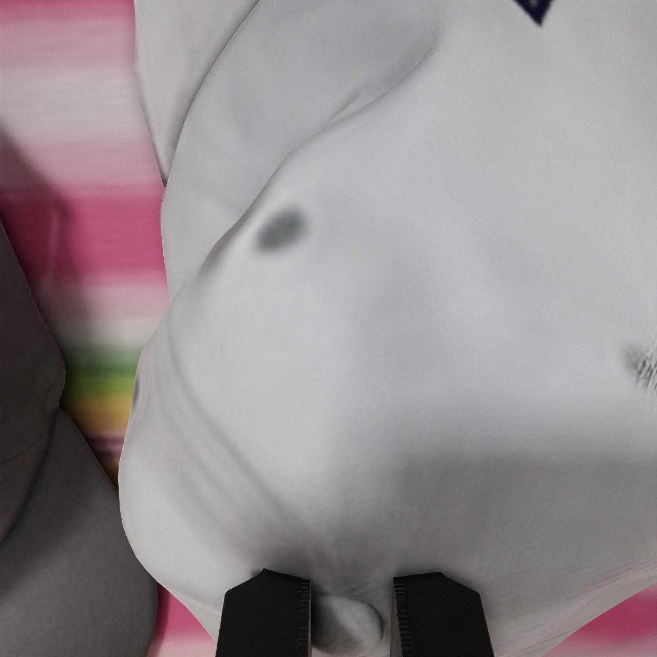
Tell me how far into the scene pixel 18,325 sits, measured from the camera. (in centimetres) Digits only. 20.9
What's the z-distance of pixel 276,149 from the camera, in centimetres? Digits only. 15.6
Quick one: pixel 134,323 nearer the lens than pixel 613,433? Answer yes or no. No
Need depth of pixel 654,468 from the camera. (in centimetres) Digits only. 12.6
